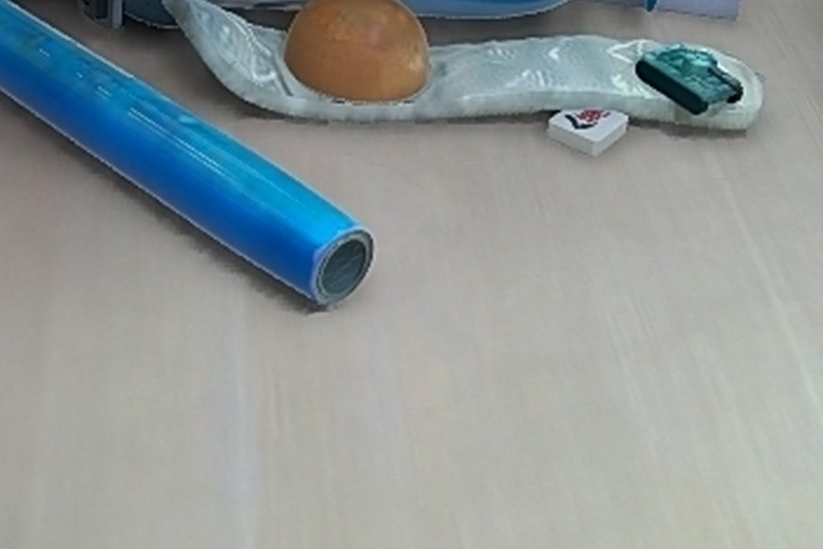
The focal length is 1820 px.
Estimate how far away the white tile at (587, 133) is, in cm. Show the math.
Physical size: about 4.7 cm
Edges: (546, 133), (623, 133)
Apparent size = 623 - 546 = 77 px
Distance = focal length * physical size / apparent size = 1820 * 4.7 / 77 = 111.1 cm
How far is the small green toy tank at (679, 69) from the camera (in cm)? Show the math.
Physical size: about 5.6 cm
Edges: (652, 51), (729, 102)
Apparent size = sqrt((729 - 652)^2 + (102 - 51)^2) = 92 px
Distance = focal length * physical size / apparent size = 1820 * 5.6 / 92 = 110.8 cm
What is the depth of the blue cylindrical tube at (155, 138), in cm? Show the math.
Physical size: about 4.5 cm
Edges: (129, 179), (177, 105)
Apparent size = sqrt((177 - 129)^2 + (179 - 105)^2) = 88 px
Distance = focal length * physical size / apparent size = 1820 * 4.5 / 88 = 93.1 cm
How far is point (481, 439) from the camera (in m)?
0.834
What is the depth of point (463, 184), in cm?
101.1
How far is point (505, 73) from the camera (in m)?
1.074
